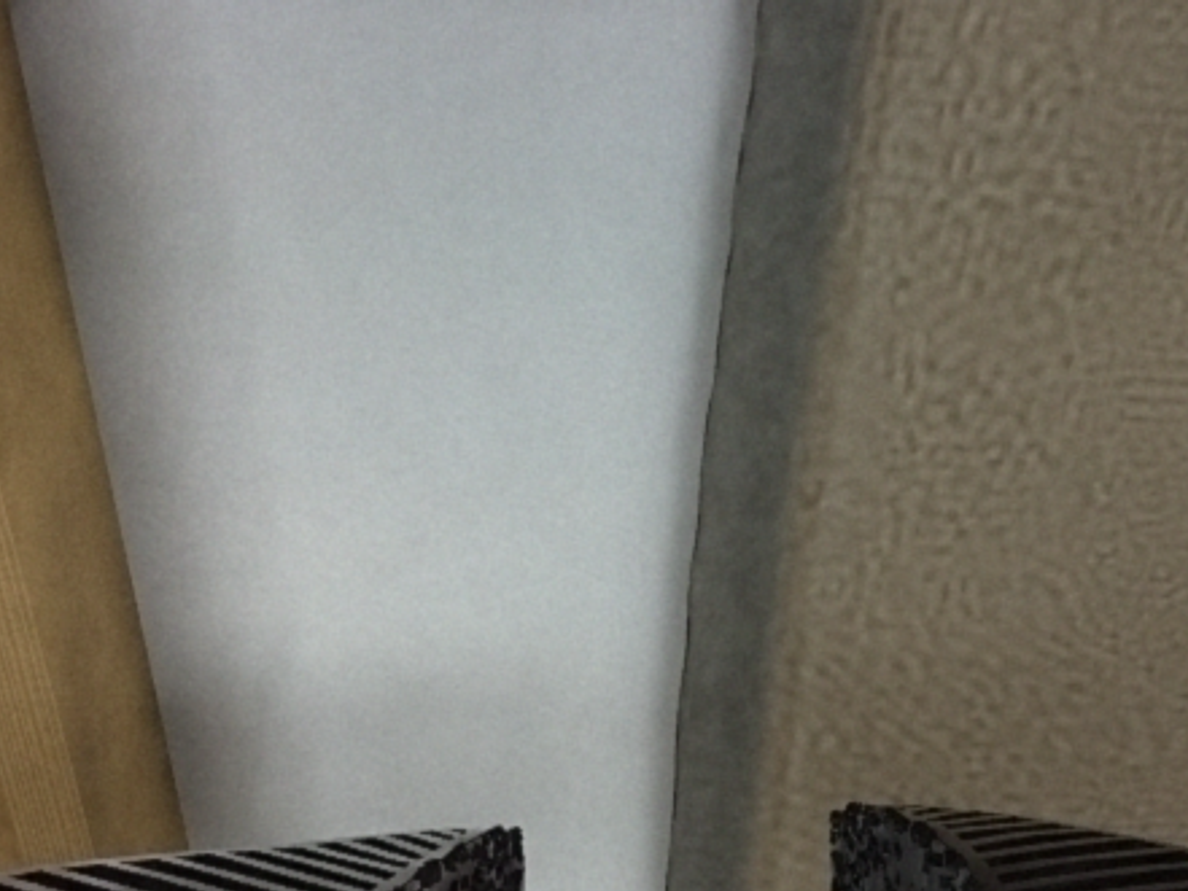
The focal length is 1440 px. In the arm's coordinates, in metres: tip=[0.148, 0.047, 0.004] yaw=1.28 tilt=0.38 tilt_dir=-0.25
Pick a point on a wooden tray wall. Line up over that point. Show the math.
Wooden tray wall: pixel (92, 773)
Going straight down, the gripper lands at: (671, 573)
Offset right in the image ≈ -0.065 m
Offset up in the image ≈ -0.013 m
Image right, in the arm's axes = (cos(yaw), sin(yaw)) = (cos(1.28), sin(1.28)) = (0.287, 0.958)
Image up, in the arm's axes = (-sin(yaw), cos(yaw)) = (-0.958, 0.287)
Move = offset right × image right + offset up × image up = -0.065 × (0.287, 0.958) + (-0.013) × (-0.958, 0.287) = (-0.006, -0.066) m
New position = tip + move = (0.148, 0.047) + (-0.006, -0.066) = (0.142, -0.019) m
Distance to move = √((-0.006)² + (-0.066)²) = 0.066 m
Lined up already (within 0.02 m)? 0.066 ≥ 0.02, so no
